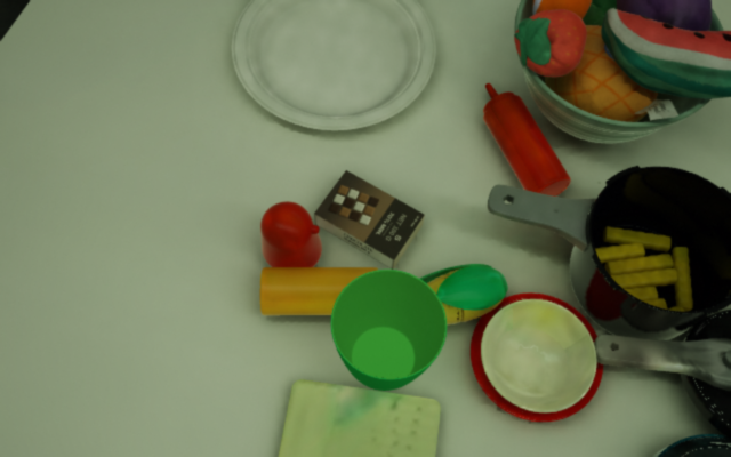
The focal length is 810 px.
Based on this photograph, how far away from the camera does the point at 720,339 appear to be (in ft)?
1.943

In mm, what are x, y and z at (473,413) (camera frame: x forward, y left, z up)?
(594, -79, -135)

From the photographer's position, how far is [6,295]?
62.2cm

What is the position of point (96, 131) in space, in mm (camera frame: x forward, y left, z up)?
(688, 228, 82)

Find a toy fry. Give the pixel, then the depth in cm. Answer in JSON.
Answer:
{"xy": [656, 281], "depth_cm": 63.1}

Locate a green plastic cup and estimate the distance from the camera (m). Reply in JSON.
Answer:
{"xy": [404, 311], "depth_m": 0.594}

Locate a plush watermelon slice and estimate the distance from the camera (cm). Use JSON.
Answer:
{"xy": [649, 64], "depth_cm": 59.2}

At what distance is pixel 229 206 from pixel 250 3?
196mm

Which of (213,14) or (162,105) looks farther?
(213,14)

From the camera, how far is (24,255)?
2.090 feet

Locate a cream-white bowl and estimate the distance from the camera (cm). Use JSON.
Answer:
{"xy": [524, 368], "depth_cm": 60.3}

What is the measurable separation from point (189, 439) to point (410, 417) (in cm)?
15.9

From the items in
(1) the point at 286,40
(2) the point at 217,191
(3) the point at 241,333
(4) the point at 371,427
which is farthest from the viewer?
(1) the point at 286,40

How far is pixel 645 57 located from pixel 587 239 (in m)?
0.141

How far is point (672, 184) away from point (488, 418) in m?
0.221

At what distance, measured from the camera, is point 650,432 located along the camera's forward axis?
592mm

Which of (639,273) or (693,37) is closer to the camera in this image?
(693,37)

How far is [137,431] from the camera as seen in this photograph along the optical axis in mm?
581

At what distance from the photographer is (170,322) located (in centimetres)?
61.7

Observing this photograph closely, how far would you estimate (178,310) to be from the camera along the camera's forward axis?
0.621 m

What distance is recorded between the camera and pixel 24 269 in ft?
2.074
